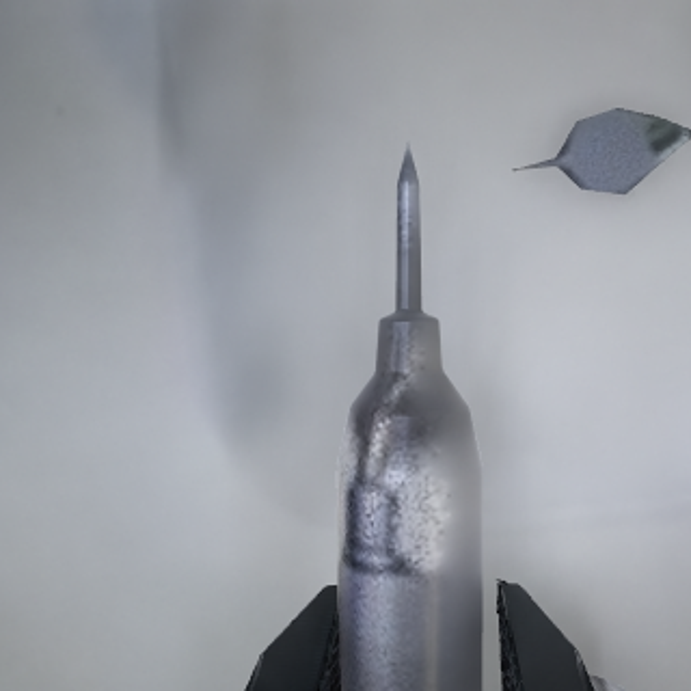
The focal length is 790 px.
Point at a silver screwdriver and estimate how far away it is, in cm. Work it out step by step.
Pixel: (409, 618)
Edges: (348, 416), (470, 416)
Size in the image = 470 − 348 = 122 px
Actual size ≈ 1.6 cm
Distance from the camera = focal length × actual size ÷ size in the image = 790 × 1.6 ÷ 122 = 10.4 cm
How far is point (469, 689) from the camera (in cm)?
10.2
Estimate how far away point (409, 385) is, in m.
0.100
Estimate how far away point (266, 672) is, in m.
0.090
